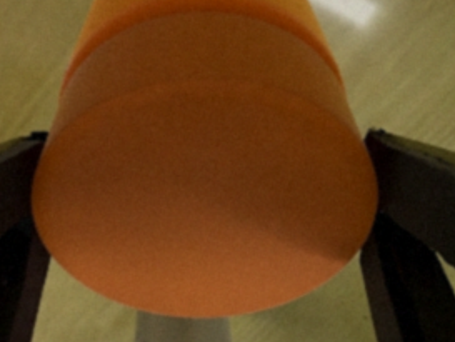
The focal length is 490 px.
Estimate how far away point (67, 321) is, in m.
0.310
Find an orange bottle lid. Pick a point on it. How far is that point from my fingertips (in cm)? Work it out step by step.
Where the fingertips would meet: at (204, 166), depth ≈ 8.0 cm
Orange bottle lid: at (189, 192), depth ≈ 6.6 cm
Ahead = object depth - fingertip depth = 6.6 - 8.0 = -1.4 cm
Right of the fingertips ≈ -0.2 cm
Down from the fingertips ≈ 0.2 cm
Distance = √(ahead² + right² + down²) = √((-1.4)² + (-0.2)² + 0.2²) = 1.4 cm
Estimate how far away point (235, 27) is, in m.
0.067
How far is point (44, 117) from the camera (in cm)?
21.7
